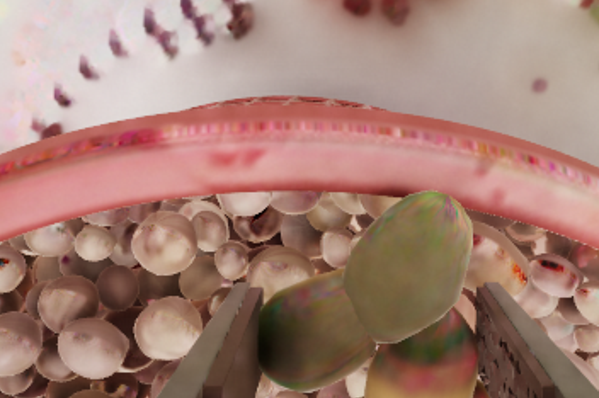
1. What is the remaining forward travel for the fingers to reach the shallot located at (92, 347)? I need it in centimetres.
6.9
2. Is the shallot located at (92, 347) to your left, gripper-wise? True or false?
True
